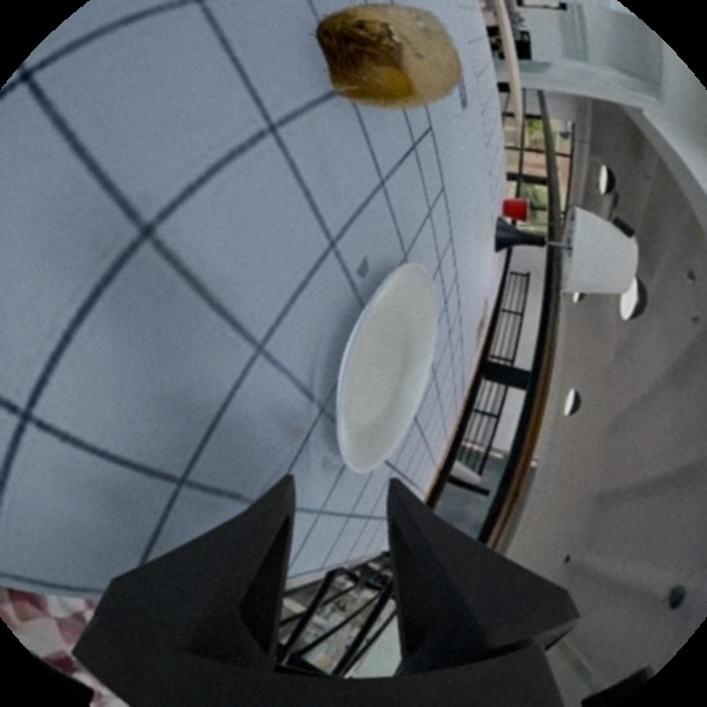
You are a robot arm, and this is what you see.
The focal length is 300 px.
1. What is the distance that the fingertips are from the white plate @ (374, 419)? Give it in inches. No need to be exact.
Approximately 6 in.
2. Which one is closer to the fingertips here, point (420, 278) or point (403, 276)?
The nearer one: point (403, 276).
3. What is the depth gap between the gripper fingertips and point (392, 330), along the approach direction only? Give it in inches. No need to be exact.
It's 6 in.
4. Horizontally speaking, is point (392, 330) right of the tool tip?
Yes.
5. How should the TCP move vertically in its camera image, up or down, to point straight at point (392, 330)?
Up in the wrist-cam view.
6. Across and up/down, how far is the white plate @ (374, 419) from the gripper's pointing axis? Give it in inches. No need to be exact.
It's 1 in to the right and 2 in down.
